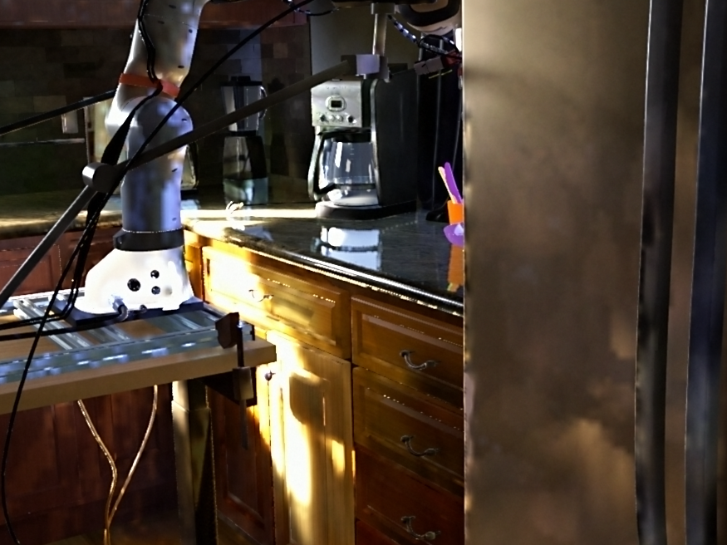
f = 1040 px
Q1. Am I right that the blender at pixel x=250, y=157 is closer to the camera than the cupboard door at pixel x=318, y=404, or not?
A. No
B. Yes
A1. A

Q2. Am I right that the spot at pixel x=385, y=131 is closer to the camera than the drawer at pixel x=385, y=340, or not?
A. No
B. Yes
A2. A

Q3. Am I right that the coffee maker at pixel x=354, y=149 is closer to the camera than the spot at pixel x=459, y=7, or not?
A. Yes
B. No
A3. B

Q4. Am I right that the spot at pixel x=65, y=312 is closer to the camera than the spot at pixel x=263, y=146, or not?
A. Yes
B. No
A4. A

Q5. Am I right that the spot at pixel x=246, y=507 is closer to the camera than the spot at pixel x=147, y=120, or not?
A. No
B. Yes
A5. A

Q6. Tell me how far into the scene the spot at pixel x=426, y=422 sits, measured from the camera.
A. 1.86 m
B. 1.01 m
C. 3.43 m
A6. A

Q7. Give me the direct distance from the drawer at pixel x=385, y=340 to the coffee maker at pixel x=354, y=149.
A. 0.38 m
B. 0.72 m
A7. B

